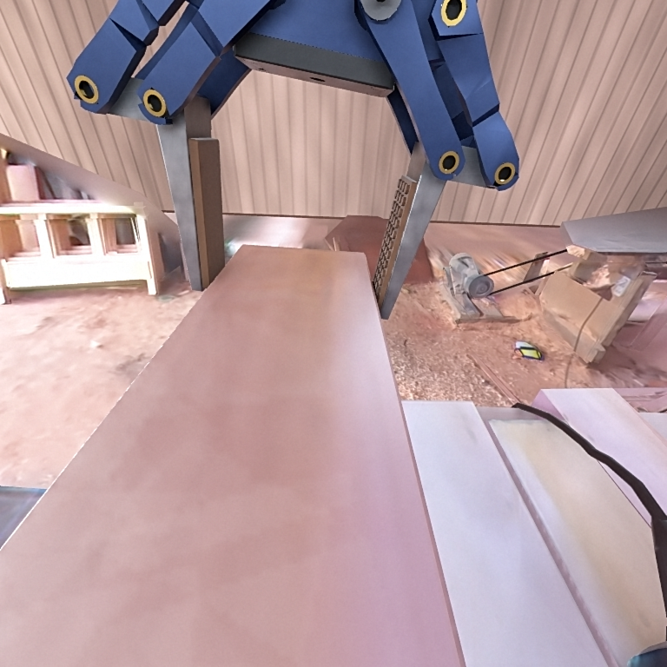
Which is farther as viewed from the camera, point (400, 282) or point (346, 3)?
point (400, 282)

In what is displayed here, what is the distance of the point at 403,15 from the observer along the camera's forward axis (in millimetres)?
72

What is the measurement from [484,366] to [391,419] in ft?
6.505

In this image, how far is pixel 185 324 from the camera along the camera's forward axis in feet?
0.309

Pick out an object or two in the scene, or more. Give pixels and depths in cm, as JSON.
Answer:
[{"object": "black cord", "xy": [638, 486], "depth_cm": 16.5}]

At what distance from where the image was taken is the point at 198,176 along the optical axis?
0.322ft

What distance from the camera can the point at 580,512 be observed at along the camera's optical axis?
0.194 m

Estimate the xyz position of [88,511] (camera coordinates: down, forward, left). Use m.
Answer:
(0.030, 0.049, 0.041)

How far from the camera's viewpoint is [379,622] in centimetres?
4.0

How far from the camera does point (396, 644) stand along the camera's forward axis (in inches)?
1.52

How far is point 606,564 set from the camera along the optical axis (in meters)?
0.171

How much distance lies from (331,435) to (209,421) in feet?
0.089

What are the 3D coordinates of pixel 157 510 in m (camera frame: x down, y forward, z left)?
(0.030, 0.050, 0.030)

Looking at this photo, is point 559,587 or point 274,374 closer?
point 274,374

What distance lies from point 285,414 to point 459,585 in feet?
0.572

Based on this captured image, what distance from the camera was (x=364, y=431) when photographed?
66 millimetres

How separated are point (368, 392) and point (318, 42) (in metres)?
0.095
